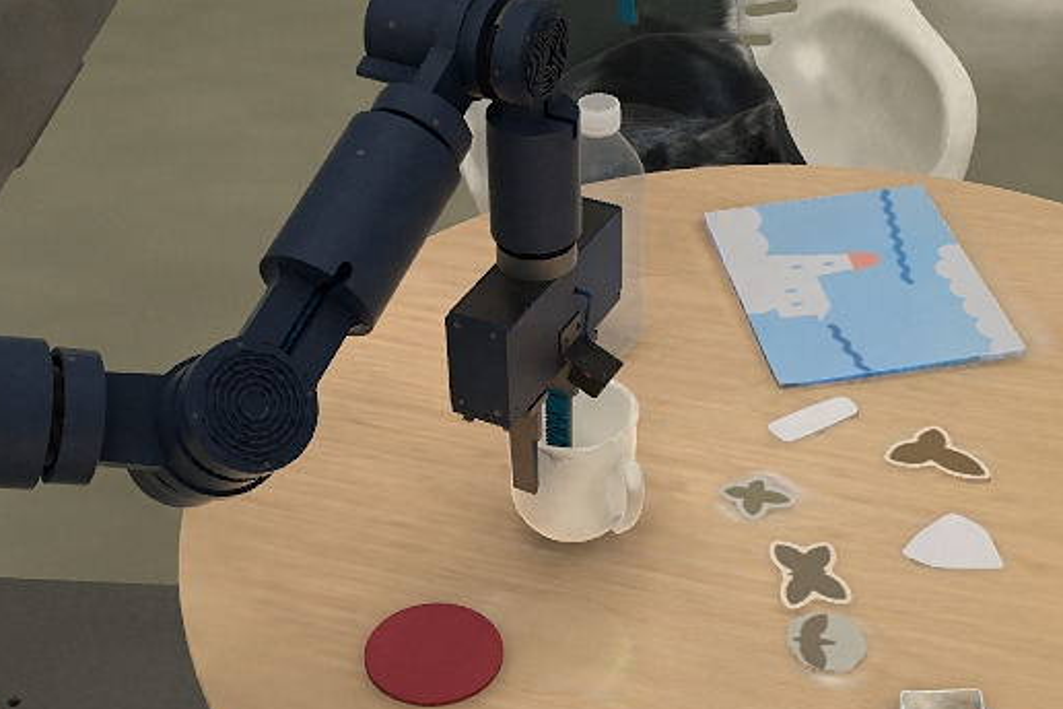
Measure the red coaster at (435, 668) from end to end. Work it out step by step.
True size ≈ 9.2 cm
Edge pixels: (364, 654), (502, 654)
Size in pixels = 502 - 364 = 138 px
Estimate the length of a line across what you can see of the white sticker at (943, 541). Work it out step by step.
True size ≈ 5.7 cm
Edge pixels: (911, 541), (992, 541)
Size in pixels = 992 - 911 = 81 px
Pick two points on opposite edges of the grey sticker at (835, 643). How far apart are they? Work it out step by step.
True size ≈ 5.2 cm
Edge pixels: (787, 635), (867, 649)
Size in pixels = √((867 - 787)² + (649 - 635)²) = 81 px
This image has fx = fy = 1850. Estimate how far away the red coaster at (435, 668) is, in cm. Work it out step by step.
Depth = focal length × true size / size in pixels = 1850 × 9.2 / 138 = 123.3 cm
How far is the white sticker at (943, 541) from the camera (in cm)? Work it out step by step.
Depth = focal length × true size / size in pixels = 1850 × 5.7 / 81 = 130.2 cm
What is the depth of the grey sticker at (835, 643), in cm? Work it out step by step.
Depth = focal length × true size / size in pixels = 1850 × 5.2 / 81 = 118.8 cm
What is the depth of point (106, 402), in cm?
101.0
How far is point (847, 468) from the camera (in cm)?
138.0
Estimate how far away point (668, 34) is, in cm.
229.2
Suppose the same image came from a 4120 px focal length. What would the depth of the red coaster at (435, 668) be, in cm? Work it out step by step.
Depth = focal length × true size / size in pixels = 4120 × 9.2 / 138 = 274.7 cm
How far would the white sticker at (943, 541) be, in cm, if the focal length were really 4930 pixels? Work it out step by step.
Depth = focal length × true size / size in pixels = 4930 × 5.7 / 81 = 346.9 cm
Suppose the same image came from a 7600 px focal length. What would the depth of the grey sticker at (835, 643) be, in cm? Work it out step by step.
Depth = focal length × true size / size in pixels = 7600 × 5.2 / 81 = 487.9 cm
